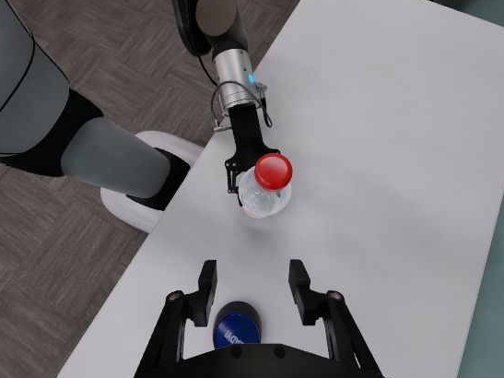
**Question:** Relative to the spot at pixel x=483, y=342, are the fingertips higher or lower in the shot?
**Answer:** higher

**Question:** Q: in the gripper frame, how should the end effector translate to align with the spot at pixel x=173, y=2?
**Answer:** left: 10.5 cm, then up: 26.6 cm

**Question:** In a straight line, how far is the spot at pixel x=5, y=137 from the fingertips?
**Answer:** roughly 36.3 cm

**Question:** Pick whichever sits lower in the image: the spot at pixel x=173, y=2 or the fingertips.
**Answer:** the fingertips

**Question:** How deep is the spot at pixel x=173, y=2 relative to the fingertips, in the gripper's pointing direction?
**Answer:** roughly 19.9 cm

